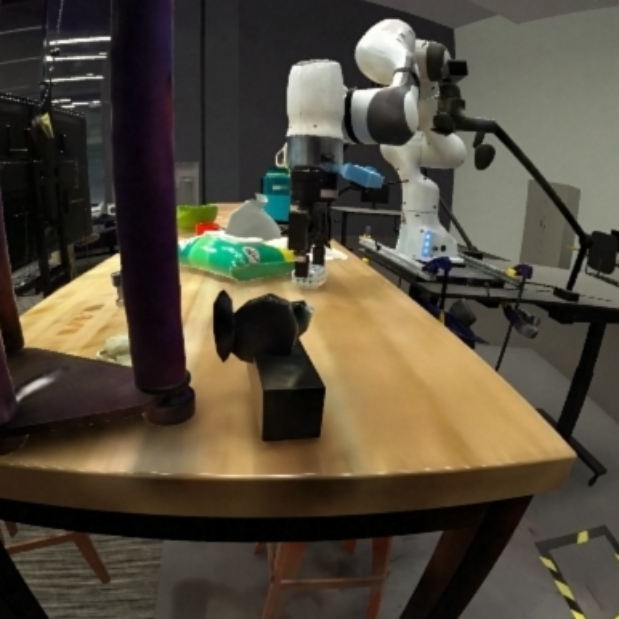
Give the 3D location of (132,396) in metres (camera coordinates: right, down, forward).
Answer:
(-0.122, 0.059, 0.257)

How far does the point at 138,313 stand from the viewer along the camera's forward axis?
241 millimetres

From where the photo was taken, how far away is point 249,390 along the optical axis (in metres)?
0.328

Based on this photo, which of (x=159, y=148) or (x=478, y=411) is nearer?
(x=159, y=148)

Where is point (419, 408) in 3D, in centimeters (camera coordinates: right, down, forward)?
(9.2, 7.8, 32.0)

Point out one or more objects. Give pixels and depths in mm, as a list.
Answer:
- stool (279, 566): 817 mm
- black rectangular block (267, 340): 295 mm

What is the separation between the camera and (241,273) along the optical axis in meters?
0.659

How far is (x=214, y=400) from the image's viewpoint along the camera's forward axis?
1.012ft

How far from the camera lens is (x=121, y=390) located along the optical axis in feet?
0.864

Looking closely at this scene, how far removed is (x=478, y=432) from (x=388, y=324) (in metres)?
0.237

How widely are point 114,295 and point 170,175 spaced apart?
0.418m

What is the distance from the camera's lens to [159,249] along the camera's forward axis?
0.234 m

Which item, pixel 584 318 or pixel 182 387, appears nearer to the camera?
pixel 182 387

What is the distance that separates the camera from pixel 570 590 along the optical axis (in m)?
0.982

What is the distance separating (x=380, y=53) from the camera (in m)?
0.676

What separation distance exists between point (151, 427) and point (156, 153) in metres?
0.187

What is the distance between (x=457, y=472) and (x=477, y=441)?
41 millimetres

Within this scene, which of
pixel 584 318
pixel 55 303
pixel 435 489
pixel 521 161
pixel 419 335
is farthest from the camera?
pixel 584 318
